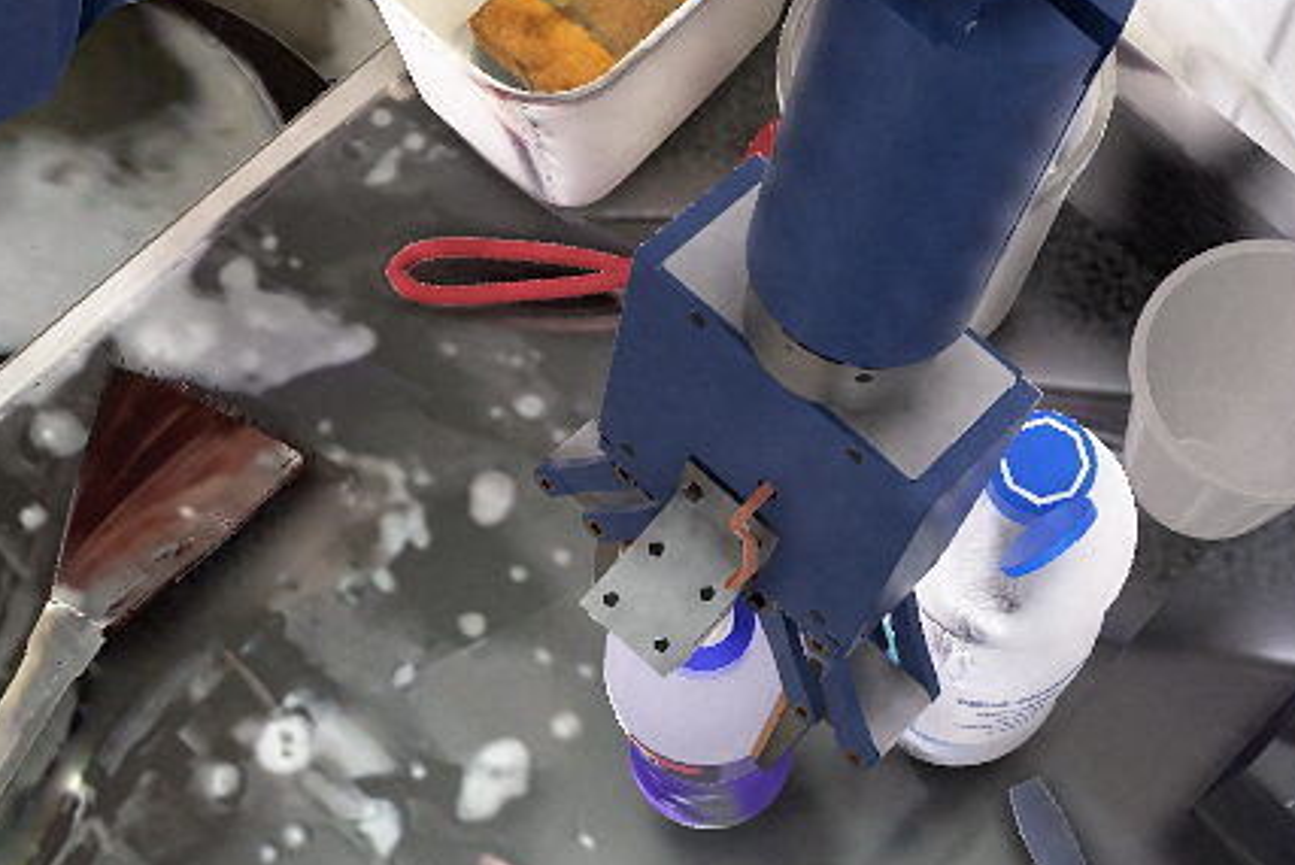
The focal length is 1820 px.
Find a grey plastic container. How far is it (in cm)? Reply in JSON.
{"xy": [1247, 380], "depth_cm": 73.1}
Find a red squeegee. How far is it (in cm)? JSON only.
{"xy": [450, 247], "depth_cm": 77.0}
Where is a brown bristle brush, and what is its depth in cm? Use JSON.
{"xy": [128, 514], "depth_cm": 71.7}
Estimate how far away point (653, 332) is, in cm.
39.1
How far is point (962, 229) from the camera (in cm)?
31.2
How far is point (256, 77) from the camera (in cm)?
115.4
